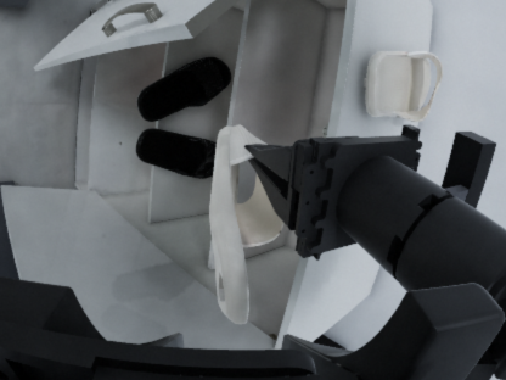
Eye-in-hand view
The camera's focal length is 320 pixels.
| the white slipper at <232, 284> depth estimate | 16.0 cm. |
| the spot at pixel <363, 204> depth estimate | 16.5 cm. |
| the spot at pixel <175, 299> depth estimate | 45.0 cm. |
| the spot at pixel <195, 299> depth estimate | 46.6 cm. |
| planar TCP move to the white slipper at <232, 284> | Left 0.0 cm, up 2.1 cm. |
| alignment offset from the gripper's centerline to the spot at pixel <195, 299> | Left 6.0 cm, down 20.6 cm. |
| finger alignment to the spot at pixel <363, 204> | Right 7.1 cm, up 5.7 cm. |
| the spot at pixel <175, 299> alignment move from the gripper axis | Left 8.7 cm, down 19.5 cm. |
